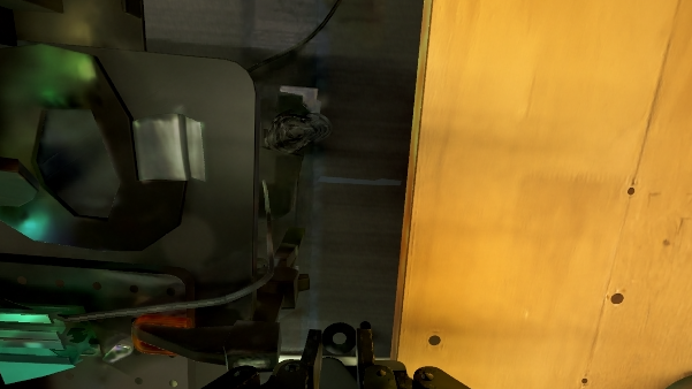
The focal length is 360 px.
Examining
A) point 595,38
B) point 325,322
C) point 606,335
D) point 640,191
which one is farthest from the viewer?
point 325,322

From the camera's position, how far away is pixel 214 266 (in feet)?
0.85

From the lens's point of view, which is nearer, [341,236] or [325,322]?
[341,236]

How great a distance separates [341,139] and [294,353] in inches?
30.24

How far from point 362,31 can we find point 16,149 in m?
0.92

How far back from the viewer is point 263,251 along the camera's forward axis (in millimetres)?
1163

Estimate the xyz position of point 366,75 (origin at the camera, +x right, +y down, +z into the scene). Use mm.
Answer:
(60, -347, 1031)

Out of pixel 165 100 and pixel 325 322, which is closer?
pixel 165 100

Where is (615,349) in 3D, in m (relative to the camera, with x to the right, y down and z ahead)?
(0.198, 0.114, 0.261)

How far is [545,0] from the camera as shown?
8.03 inches

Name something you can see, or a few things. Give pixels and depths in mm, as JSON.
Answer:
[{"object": "washer", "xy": [332, 330], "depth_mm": 185}]

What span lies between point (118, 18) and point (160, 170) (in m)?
0.10

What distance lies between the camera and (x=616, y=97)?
0.713ft

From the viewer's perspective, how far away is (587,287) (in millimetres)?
249

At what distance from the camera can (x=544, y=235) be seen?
239 millimetres

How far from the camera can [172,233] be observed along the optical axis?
25.3cm

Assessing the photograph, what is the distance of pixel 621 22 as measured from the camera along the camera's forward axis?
0.21 metres

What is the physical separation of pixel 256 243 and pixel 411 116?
34.57 inches
